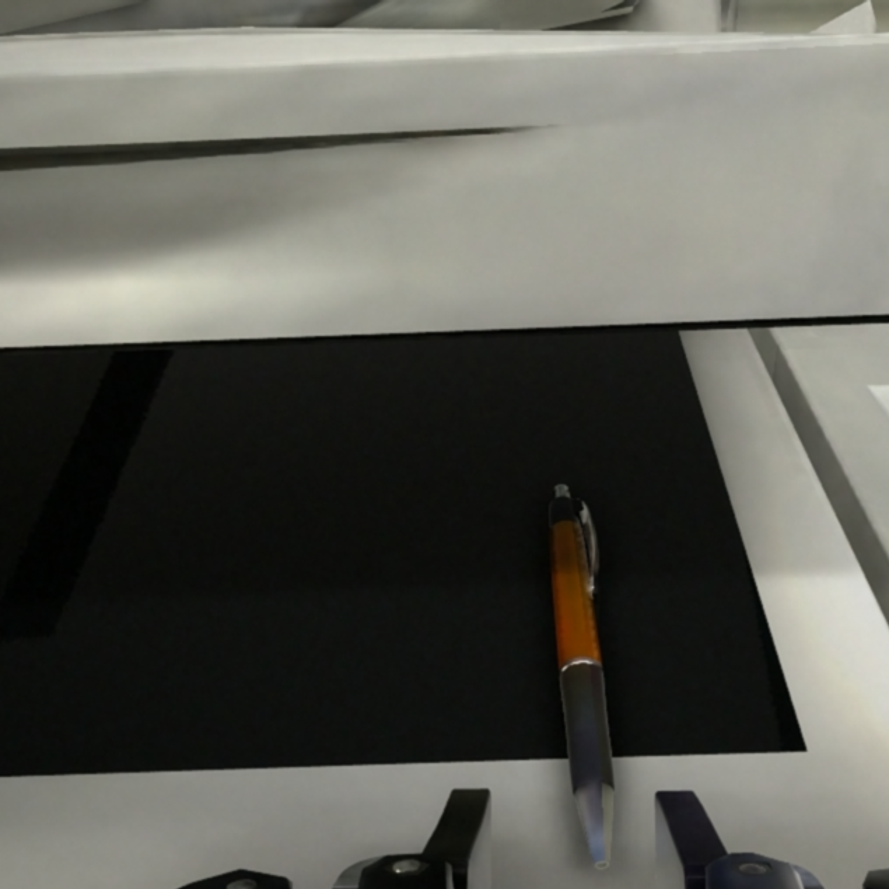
sideways alignment to the point at <209, 678> (inches; count left as positive) = +4.2
the point at <826, 595> left-right relation to gripper = right
the writing instrument offset left or right of the gripper (inches; use signs: + is left) = -0.2
the writing instrument approach depth from the fingertips (inches) = 2.8
the point at <826, 595> ahead of fingertips along the approach axis (inches) = 4.1
